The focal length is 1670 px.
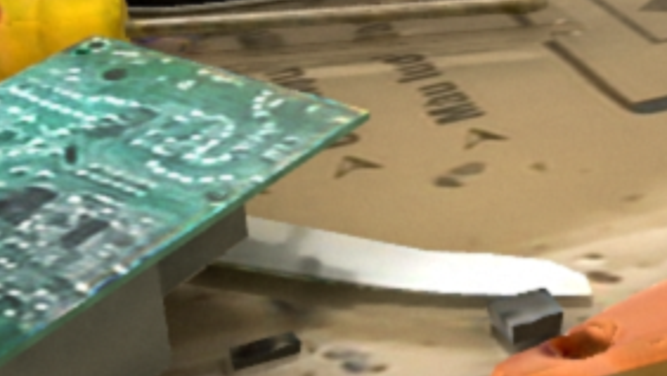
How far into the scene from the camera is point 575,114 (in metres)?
0.37

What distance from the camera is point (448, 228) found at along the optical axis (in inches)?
12.95

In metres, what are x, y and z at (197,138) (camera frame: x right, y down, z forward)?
(-0.024, -0.009, 0.299)

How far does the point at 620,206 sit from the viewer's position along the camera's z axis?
1.086ft

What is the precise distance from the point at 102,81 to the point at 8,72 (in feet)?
0.28

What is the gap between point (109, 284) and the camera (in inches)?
10.18

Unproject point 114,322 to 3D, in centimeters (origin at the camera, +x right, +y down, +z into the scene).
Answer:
(-3.5, 2.2, 26.8)

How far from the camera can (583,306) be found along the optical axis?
29.9 centimetres

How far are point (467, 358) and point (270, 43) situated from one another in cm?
15.4

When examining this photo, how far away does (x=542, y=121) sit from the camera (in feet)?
1.21

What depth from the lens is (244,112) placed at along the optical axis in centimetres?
30.6

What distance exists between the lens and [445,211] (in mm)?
335

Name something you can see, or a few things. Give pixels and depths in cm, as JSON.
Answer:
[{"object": "yellow handled knife", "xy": [452, 273], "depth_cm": 30.8}]
